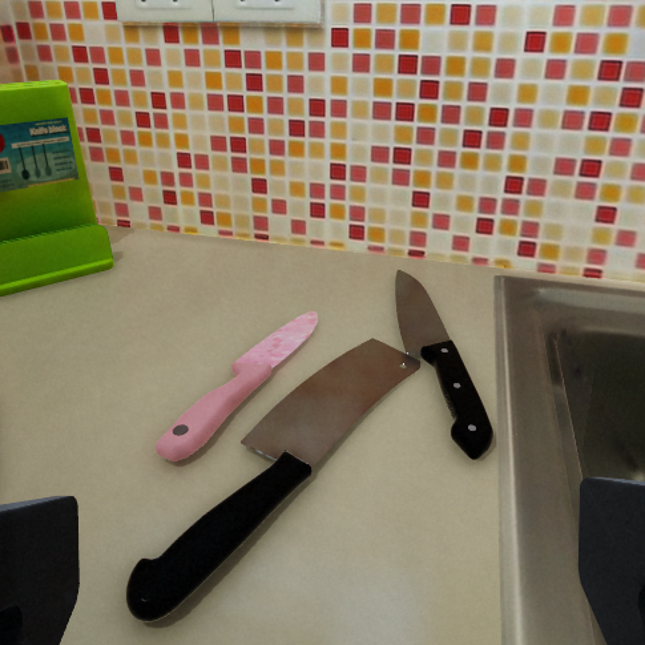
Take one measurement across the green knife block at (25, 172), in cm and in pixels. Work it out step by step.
Actual span ≈ 21.8 cm
Endpoints: (3, 84), (53, 283)
Span in the image = √((53 − 3)² + (283 − 84)²) = 205 px
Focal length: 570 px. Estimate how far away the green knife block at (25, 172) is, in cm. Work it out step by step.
Depth = focal length × actual span ÷ span in the image = 570 × 21.8 ÷ 205 = 60.6 cm
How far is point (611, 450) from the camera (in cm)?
62.7
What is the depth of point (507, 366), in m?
0.499
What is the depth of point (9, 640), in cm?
6.3
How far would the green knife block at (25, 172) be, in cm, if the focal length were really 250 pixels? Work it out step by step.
Depth = focal length × actual span ÷ span in the image = 250 × 21.8 ÷ 205 = 26.6 cm
